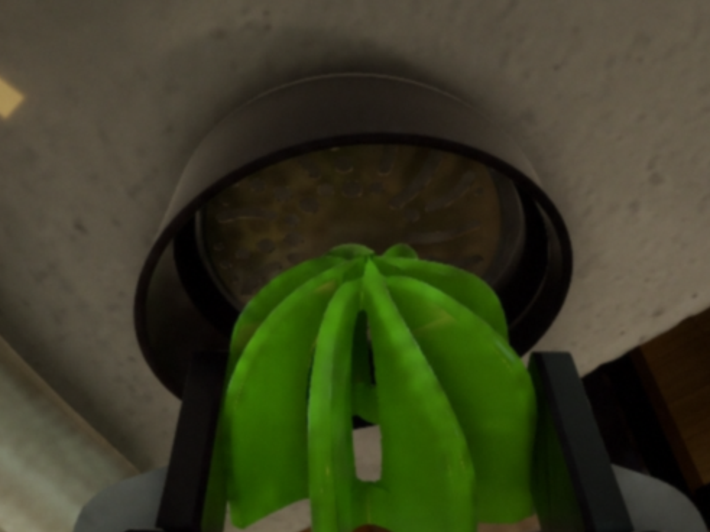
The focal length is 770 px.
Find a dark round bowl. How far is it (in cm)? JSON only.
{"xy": [369, 110], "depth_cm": 13.8}
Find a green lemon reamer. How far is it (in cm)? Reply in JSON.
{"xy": [291, 434], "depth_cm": 13.6}
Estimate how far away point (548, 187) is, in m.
0.177
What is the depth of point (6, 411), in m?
0.181
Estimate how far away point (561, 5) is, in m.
0.151
